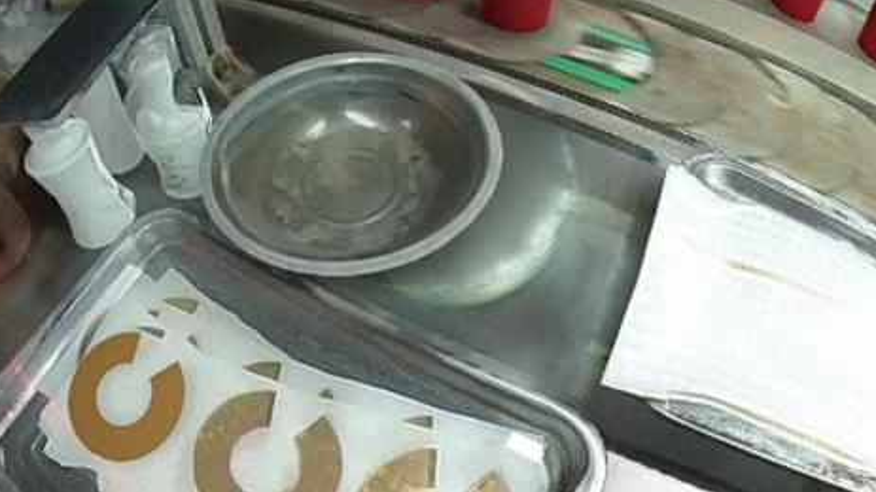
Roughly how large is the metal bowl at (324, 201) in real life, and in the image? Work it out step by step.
True span: about 20.3 cm
Edge pixels: (200, 188), (500, 138)
Span in the image = sqrt((500 - 200)^2 + (188 - 138)^2) = 304 px
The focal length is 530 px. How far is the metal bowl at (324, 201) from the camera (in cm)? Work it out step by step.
Distance = focal length * true span / span in the image = 530 * 20.3 / 304 = 35.4 cm
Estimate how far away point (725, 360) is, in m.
0.250
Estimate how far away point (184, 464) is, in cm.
24.8
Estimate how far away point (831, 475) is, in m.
0.192
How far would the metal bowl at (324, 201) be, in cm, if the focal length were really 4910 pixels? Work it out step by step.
Distance = focal length * true span / span in the image = 4910 * 20.3 / 304 = 327.9 cm
